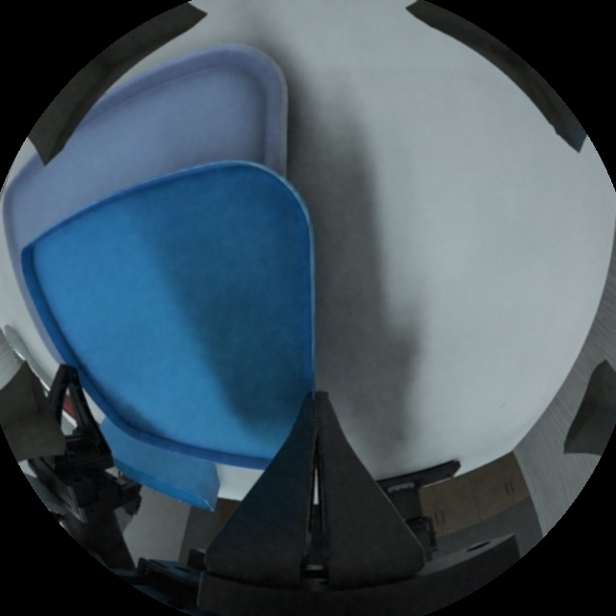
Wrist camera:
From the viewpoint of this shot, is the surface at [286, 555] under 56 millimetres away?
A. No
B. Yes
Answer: B.
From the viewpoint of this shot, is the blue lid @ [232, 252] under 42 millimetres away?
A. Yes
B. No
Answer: B.
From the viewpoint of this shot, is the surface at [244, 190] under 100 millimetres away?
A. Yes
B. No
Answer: A.
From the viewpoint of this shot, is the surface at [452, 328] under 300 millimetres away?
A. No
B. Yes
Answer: B.
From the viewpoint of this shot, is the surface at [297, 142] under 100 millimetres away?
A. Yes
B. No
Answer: A.
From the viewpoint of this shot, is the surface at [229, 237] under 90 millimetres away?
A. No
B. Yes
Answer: B.
